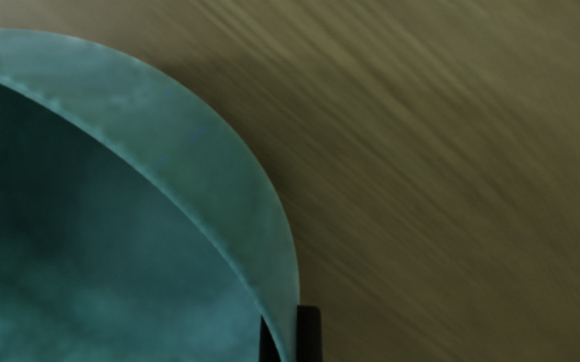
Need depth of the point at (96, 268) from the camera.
7.9 in.
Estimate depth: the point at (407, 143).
6.0 in.
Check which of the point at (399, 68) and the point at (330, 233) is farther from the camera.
The point at (330, 233).
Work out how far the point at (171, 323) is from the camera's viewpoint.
7.9 in.
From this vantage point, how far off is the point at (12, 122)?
6.5 in.
